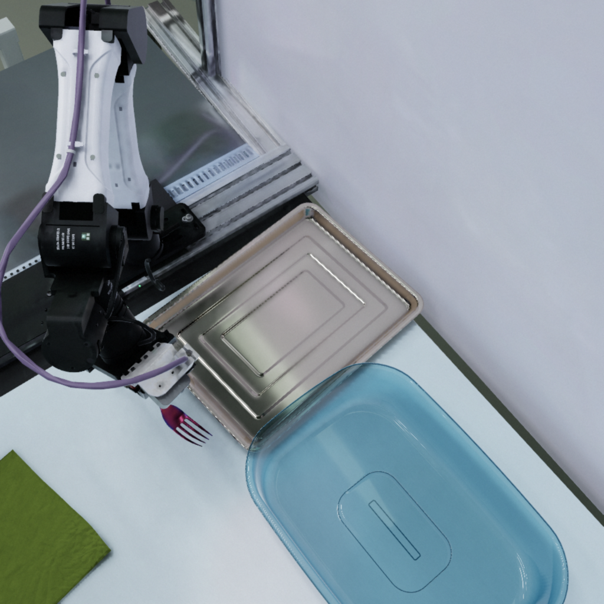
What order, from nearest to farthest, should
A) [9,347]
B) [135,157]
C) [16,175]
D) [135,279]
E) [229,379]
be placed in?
[9,347]
[135,157]
[229,379]
[135,279]
[16,175]

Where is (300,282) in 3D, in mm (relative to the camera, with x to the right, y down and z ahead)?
(-2, -30, 1175)

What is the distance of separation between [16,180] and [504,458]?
86.0 cm

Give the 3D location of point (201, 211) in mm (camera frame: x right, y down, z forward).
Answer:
(-160, -144, 1235)

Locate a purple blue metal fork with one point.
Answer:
[173,421]

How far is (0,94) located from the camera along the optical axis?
133.5 centimetres

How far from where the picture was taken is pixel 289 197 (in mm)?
1258

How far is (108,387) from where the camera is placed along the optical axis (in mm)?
754

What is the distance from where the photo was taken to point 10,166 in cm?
126.2

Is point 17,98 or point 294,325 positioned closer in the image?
point 294,325

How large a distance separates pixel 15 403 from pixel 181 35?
745 mm

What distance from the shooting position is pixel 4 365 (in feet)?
3.609

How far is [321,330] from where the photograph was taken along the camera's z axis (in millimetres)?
1138

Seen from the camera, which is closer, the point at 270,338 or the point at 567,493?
the point at 567,493

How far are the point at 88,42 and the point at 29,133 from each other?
0.548 m

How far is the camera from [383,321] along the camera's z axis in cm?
115.0

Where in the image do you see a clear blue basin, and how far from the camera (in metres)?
(386,522), 1.003 metres

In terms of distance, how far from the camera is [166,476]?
1024 mm

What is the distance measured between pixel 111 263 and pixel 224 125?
0.573 meters
